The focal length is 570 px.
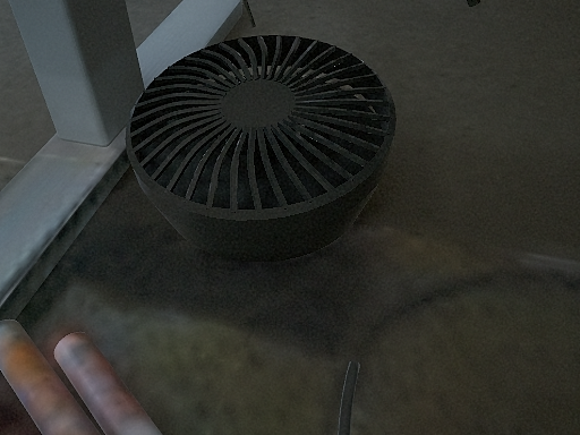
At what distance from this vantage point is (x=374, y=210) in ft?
1.548

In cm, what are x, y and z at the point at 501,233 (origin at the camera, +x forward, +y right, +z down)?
(44.8, 16.5, 1.3)

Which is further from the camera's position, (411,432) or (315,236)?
(315,236)

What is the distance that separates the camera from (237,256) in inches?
16.78

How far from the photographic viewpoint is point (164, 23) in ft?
2.192

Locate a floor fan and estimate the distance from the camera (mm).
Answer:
(240, 176), 420 mm

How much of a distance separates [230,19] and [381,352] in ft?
1.553

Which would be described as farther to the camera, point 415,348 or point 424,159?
point 424,159

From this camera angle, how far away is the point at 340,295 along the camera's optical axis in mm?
408

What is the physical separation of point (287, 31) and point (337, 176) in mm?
359

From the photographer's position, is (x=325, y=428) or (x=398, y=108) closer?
(x=325, y=428)

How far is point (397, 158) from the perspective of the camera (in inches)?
20.53

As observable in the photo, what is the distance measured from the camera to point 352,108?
0.482 metres

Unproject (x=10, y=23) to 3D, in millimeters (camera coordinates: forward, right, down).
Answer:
(748, -365, -254)

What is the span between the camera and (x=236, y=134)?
1.349ft

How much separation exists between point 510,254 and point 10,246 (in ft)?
1.200

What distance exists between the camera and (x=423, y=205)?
0.474 metres

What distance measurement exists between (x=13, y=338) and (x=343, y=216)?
0.737 feet
